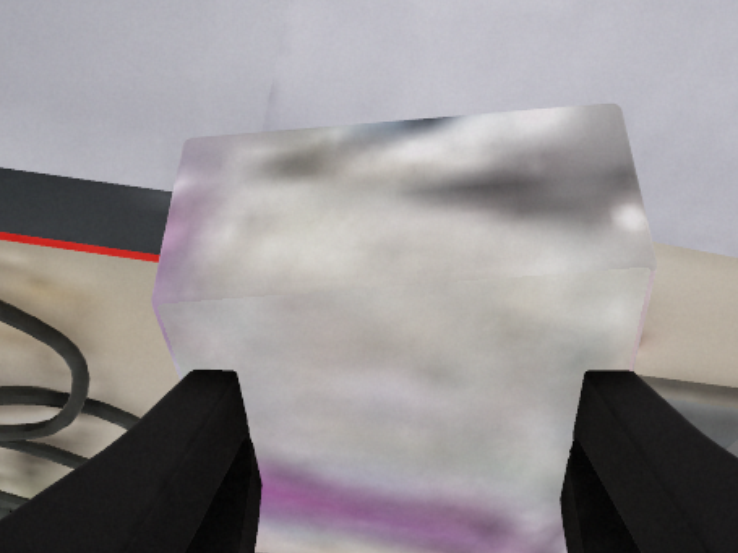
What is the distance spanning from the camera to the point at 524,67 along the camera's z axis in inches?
5.86

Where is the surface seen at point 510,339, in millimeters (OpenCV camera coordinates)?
(15, 7, 93)

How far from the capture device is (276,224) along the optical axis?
9.4 centimetres

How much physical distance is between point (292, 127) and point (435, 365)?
0.265 ft

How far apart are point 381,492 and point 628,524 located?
0.039m

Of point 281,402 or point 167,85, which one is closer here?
point 281,402

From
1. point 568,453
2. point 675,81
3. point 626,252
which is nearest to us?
point 626,252

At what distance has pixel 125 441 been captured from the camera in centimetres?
8.1

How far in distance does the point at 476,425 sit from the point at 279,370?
0.024 m

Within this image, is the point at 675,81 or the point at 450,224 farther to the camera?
the point at 675,81

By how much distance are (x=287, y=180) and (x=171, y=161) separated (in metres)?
0.081

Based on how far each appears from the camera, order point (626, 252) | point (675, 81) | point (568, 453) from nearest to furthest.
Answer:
point (626, 252) < point (568, 453) < point (675, 81)

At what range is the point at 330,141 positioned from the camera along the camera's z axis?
100 millimetres

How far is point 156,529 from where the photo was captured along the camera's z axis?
72 mm

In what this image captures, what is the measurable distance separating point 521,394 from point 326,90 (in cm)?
7.7

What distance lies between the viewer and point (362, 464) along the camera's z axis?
110 millimetres

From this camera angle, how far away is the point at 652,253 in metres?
0.086

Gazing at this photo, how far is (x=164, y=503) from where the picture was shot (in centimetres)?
7.4

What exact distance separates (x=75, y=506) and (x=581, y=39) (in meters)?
0.110

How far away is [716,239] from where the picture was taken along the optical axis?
7.54 inches

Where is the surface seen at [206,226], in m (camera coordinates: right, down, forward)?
(-0.018, -0.006, 0.095)

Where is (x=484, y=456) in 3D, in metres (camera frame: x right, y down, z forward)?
(0.014, 0.022, 0.107)

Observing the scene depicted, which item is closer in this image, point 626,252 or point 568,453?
point 626,252
